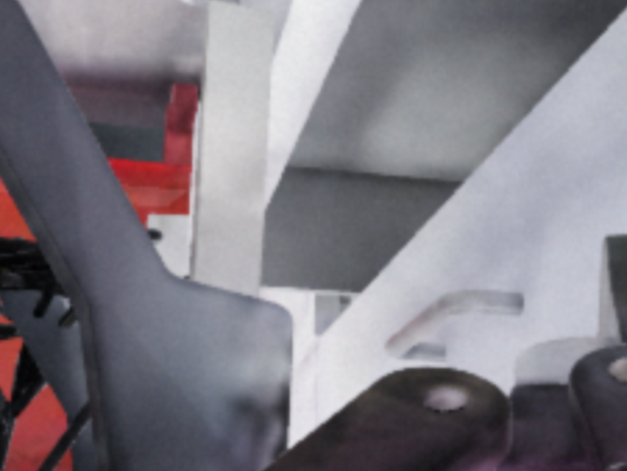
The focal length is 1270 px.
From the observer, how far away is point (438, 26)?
61.8 cm

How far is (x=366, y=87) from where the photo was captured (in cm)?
70.0

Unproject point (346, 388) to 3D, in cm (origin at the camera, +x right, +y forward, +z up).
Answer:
(1.9, 72.9, -8.8)

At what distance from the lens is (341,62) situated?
0.668 metres

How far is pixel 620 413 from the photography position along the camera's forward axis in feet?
0.375

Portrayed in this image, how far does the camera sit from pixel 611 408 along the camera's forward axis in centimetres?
11.5

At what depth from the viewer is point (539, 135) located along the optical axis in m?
0.412

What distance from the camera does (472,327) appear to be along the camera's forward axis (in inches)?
18.69

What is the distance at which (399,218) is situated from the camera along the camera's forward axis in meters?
0.841

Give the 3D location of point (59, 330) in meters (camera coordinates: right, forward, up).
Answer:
(-0.108, 0.568, -0.042)

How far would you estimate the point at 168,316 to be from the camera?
334 millimetres
